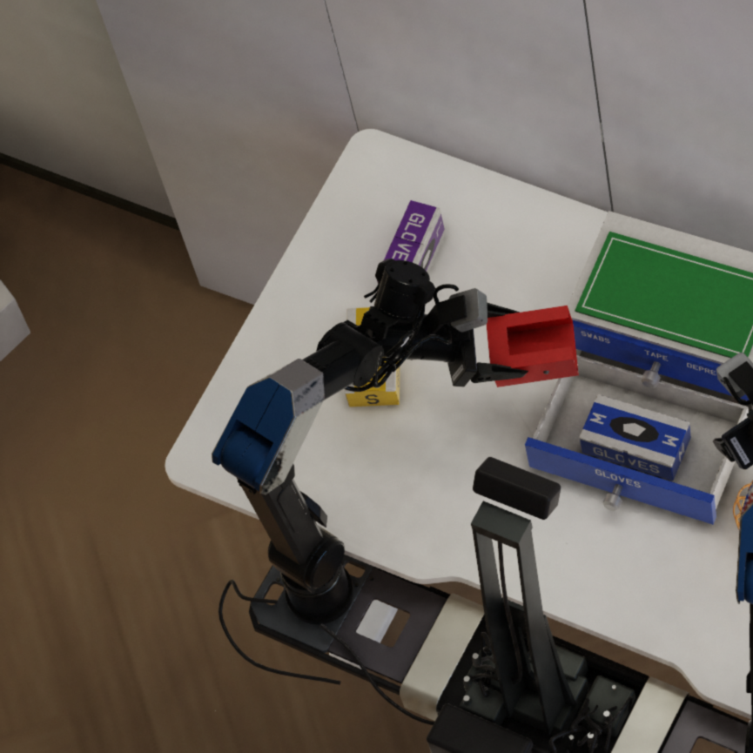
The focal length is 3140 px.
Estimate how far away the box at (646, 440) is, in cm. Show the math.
True span ≈ 13.4 cm
Edges: (586, 421), (684, 452)
Span in pixels = sqrt((684 - 586)^2 + (452 - 421)^2) = 103 px
Distance from the camera = focal length * true span / span in pixels = 3140 * 13.4 / 103 = 408.5 cm
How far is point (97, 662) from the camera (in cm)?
489.4
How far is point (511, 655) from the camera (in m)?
3.95
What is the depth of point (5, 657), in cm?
491.6
